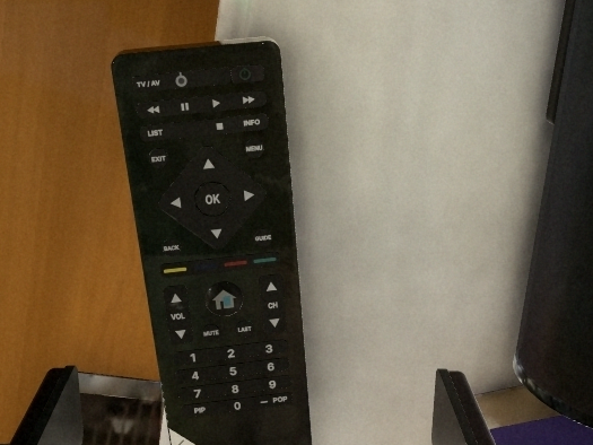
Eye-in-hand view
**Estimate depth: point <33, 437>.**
approximately 0.158m

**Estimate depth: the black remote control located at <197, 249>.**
approximately 0.273m

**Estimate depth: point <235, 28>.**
approximately 0.278m

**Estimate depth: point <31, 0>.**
approximately 0.857m

